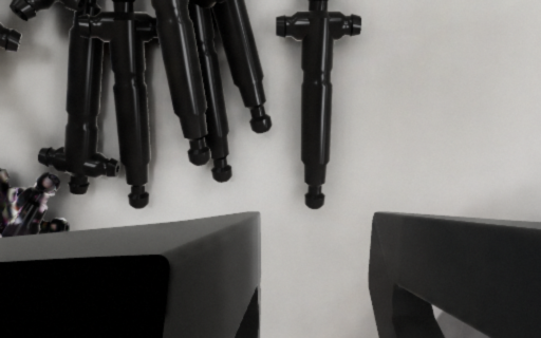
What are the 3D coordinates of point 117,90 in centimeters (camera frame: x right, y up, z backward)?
(-3.9, 2.0, -11.0)

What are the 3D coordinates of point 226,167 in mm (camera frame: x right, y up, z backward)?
(-12, 0, -121)

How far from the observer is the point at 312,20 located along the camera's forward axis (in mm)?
106

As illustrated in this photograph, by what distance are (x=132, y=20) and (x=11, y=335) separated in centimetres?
9.1

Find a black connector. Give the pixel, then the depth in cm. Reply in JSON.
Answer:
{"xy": [314, 49], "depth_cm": 10.8}

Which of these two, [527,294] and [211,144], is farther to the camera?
[211,144]

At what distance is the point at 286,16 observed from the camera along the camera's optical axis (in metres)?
0.109

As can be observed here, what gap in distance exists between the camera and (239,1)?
10.5 cm

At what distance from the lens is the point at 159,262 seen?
0.140ft

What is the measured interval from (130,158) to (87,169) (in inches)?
0.51

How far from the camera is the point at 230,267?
34mm

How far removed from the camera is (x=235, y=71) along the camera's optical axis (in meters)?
0.110

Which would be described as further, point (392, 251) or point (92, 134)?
point (92, 134)

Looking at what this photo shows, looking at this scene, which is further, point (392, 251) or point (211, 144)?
point (211, 144)

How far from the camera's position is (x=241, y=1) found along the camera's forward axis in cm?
10.6

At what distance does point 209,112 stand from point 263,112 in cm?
1.4

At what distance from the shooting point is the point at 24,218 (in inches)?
4.68
